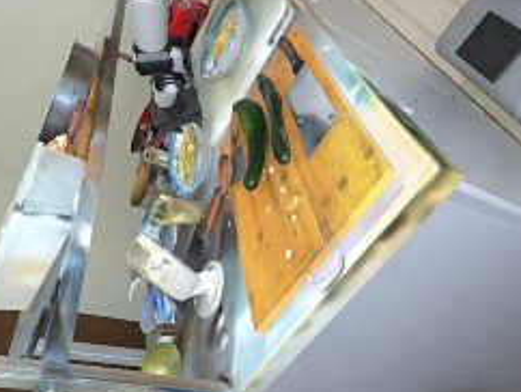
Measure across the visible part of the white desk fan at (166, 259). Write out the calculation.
Real size ≈ 19.3 cm
Opposite edges: (135, 238), (219, 295)
Apparent size = √((219 − 135)² + (295 − 238)²) = 102 px
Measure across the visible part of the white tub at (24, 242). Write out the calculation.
Real size ≈ 31.4 cm
Opposite edges: (2, 310), (66, 154)
Apparent size = √((66 − 2)² + (310 − 154)²) = 169 px
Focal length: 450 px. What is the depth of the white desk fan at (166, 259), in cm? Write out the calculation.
Depth = focal length × real size / apparent size = 450 × 19.3 / 102 = 85.1 cm
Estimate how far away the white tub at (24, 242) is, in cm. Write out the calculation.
Depth = focal length × real size / apparent size = 450 × 31.4 / 169 = 83.6 cm
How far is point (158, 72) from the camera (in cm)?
77.5
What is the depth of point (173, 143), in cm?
120.3
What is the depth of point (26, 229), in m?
0.76
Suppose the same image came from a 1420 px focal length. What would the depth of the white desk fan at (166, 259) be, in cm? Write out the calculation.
Depth = focal length × real size / apparent size = 1420 × 19.3 / 102 = 268.7 cm
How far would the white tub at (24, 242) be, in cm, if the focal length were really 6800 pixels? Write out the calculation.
Depth = focal length × real size / apparent size = 6800 × 31.4 / 169 = 1263.4 cm
